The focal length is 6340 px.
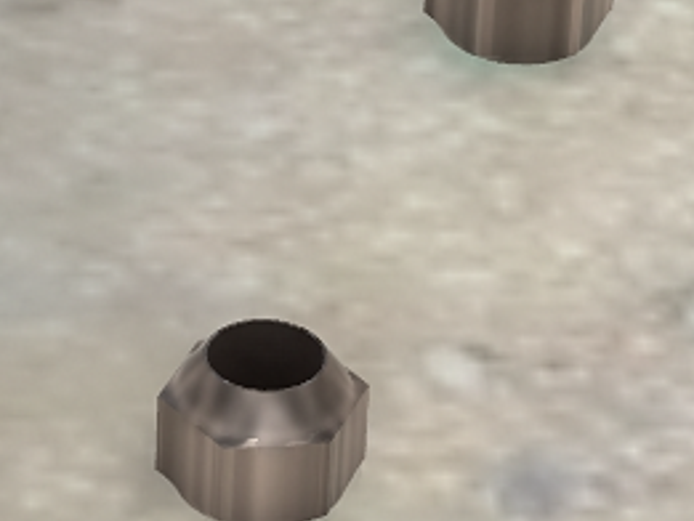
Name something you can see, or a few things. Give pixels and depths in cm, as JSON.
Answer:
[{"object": "lug nut", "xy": [291, 463], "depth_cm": 65.2}]

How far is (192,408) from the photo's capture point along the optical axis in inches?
25.70

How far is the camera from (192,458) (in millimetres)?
655

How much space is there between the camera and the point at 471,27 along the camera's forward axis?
0.728m

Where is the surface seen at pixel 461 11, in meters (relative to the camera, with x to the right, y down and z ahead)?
(0.013, -0.029, 0.729)

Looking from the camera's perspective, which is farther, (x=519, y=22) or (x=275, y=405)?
(x=519, y=22)

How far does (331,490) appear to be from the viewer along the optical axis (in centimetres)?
65.5

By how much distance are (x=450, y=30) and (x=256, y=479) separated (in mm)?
96

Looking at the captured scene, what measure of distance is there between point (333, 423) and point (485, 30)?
8.7 cm

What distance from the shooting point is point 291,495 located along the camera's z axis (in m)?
0.654

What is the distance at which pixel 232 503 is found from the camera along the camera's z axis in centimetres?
65.3

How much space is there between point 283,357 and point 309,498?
0.017 meters

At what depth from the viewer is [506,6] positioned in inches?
28.55

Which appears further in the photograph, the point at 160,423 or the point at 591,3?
the point at 591,3

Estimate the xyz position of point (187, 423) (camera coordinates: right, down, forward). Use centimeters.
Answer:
(-1.6, 1.7, 65.3)

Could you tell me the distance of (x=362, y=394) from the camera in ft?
2.158

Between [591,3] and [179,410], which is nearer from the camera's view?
[179,410]
